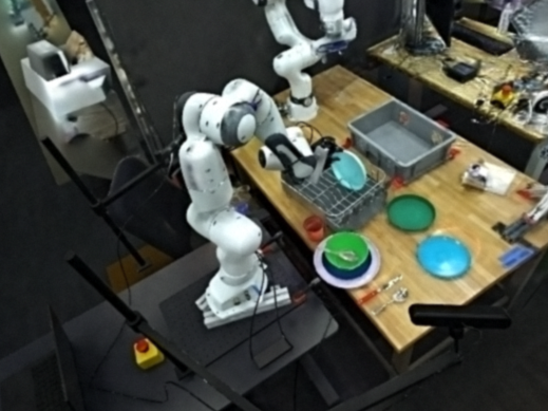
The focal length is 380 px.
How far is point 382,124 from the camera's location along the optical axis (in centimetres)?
193.9

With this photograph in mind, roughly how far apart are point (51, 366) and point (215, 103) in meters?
1.110

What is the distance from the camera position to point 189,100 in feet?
2.990

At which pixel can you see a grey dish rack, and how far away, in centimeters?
(323, 201), 164.9 centimeters

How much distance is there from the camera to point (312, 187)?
1706 mm

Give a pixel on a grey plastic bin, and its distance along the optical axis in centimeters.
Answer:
(390,137), 187.4 centimeters

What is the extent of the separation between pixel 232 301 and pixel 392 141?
1112 millimetres

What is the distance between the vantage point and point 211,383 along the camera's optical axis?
82.7cm

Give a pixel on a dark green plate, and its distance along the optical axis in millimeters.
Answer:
(418, 217), 1550 millimeters

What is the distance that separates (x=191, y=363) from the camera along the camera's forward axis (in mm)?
860

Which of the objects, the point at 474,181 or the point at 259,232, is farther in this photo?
the point at 474,181

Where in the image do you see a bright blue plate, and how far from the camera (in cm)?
[442,261], 140.3 cm

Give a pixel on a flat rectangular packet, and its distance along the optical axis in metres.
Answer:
(499, 187), 1.573 metres

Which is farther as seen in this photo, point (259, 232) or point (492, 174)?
point (492, 174)

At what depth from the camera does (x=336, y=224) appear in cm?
152.9

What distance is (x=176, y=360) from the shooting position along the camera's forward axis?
115.2 cm

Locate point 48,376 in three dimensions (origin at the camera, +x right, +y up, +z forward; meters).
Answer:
(-0.770, -0.582, 1.301)

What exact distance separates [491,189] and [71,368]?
1.673 meters

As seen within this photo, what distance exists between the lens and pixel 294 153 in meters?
1.125

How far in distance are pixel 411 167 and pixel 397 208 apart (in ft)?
0.589

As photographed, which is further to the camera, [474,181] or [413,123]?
[413,123]

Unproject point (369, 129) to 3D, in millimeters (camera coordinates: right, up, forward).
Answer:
(472, 380, 1910)
